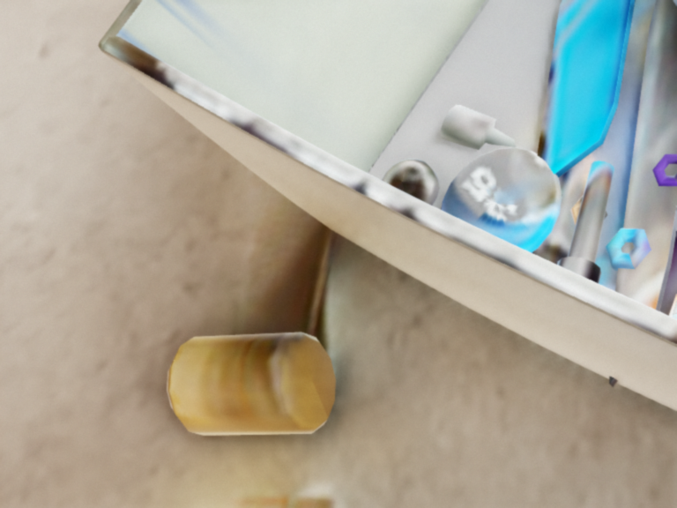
**Which of these is closer to the viewer: the golden brown cylinder @ (202, 398) or point (589, 335)? Use a full sentence.**
Between point (589, 335) and the golden brown cylinder @ (202, 398), the nearer to the camera turns out to be point (589, 335).

**From where this photo was taken, how far away is the blue strip @ (600, 56)? Use a full sentence.**
From where the picture was taken, the blue strip @ (600, 56) is about 56.4 centimetres away.

**How much distance separates the camera from point (555, 276)? Use a full sentence.**
The estimated depth of point (555, 276) from the camera is 42.4 centimetres.

**What's the range from the camera to point (455, 299)? Use a full sentence.**
From the viewpoint of this photo, point (455, 299) is 56.2 centimetres away.

**Find the real distance, not the image one, between the blue strip @ (600, 56) and the golden brown cylinder @ (202, 398). Use a full sentence.**
The vector from the blue strip @ (600, 56) to the golden brown cylinder @ (202, 398) has a length of 13.6 centimetres.

**please estimate depth for point (219, 355)
Use a full sentence.**
Looking through the camera, point (219, 355) is about 56.4 centimetres away.

**Where along the depth axis is point (223, 391), counting from the camera? Use a full sentence.**
The distance between the camera and point (223, 391) comes out to 55.9 centimetres.

**Give me the depth of point (334, 73). Use a full sentence.**
Point (334, 73) appears at a camera distance of 56.7 centimetres.

